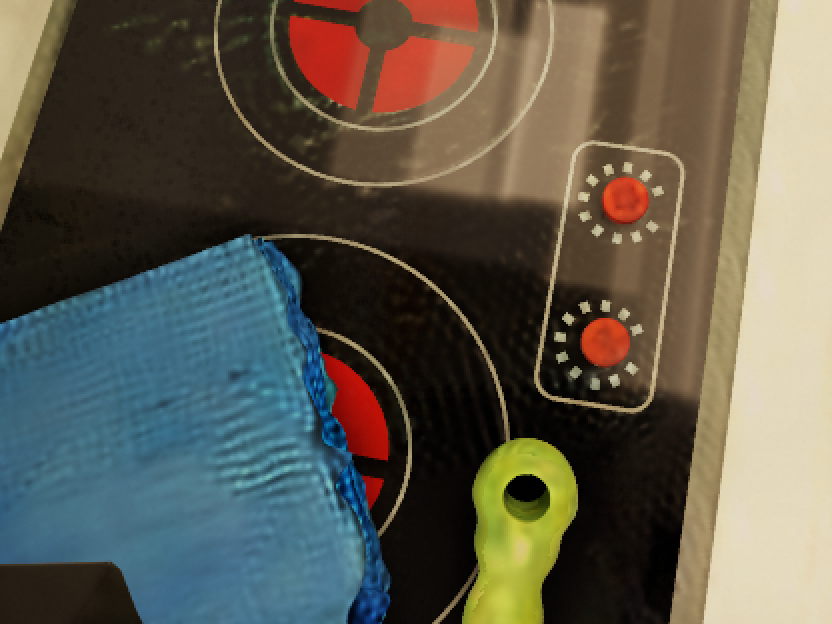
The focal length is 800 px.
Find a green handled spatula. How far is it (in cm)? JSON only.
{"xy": [517, 569], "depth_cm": 16.9}
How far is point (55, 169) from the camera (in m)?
0.208
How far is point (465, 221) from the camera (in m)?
0.205
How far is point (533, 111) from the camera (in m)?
0.211
